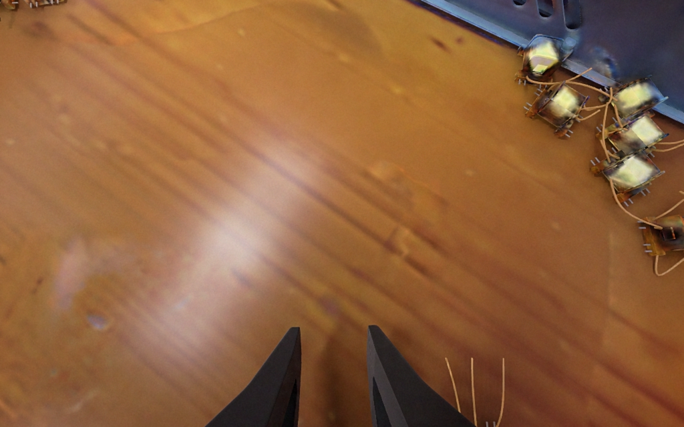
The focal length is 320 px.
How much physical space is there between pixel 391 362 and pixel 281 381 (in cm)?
2.6

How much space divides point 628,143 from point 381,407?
0.517 feet

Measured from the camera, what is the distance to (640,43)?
0.471 feet

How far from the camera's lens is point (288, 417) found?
8.7cm

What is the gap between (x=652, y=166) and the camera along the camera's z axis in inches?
5.44

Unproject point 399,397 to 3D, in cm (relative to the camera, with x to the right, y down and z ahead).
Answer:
(1.1, 3.6, 6.4)

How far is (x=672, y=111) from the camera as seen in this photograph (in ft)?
0.52

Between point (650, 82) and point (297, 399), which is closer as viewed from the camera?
point (297, 399)

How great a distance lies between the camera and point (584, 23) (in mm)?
148

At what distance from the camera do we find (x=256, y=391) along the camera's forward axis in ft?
0.22

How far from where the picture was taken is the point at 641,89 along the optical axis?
14.8 cm

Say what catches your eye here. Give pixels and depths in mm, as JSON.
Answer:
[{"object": "yellow coil", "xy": [625, 176], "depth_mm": 141}]

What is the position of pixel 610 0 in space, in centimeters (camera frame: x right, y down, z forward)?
(11.3, -9.0, 13.6)

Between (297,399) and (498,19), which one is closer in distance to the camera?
(297,399)

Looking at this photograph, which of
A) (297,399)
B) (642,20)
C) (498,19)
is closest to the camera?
(297,399)

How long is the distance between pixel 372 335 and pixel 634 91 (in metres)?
0.16

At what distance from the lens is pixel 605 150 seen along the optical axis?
5.80 inches

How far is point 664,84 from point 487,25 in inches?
3.38
